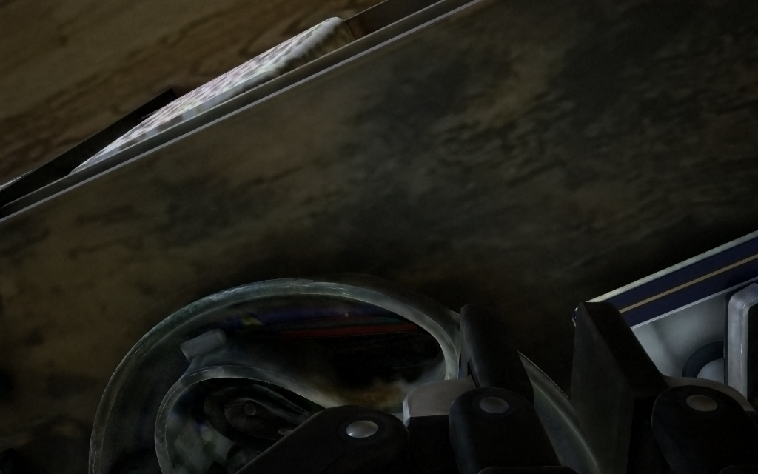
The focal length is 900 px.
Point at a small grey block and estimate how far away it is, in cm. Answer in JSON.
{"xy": [215, 334], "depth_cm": 42.7}
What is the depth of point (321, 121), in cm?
40.6
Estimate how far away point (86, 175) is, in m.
0.833
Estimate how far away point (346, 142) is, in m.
0.407
